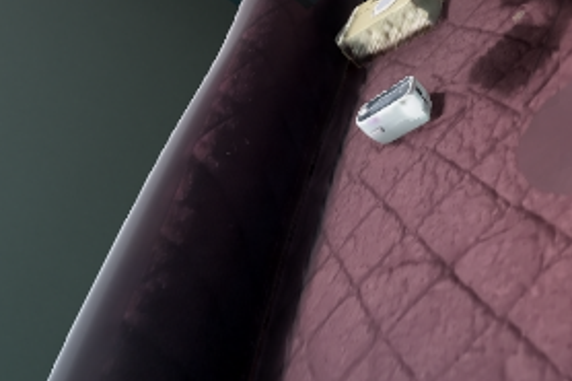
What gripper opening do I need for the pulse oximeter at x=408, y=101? 37 mm
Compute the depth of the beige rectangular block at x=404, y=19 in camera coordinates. 588 mm
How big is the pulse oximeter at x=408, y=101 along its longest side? 56 mm
